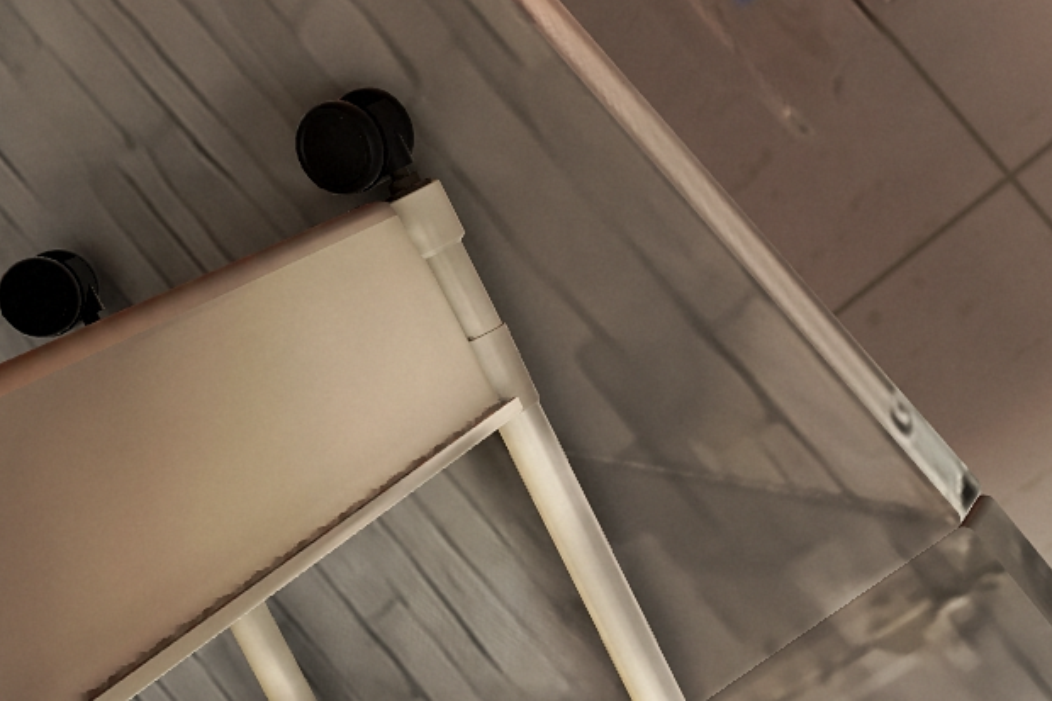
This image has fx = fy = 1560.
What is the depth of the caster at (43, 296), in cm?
56.0
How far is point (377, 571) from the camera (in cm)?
56.7
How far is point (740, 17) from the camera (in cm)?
93.5
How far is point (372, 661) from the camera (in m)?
0.584
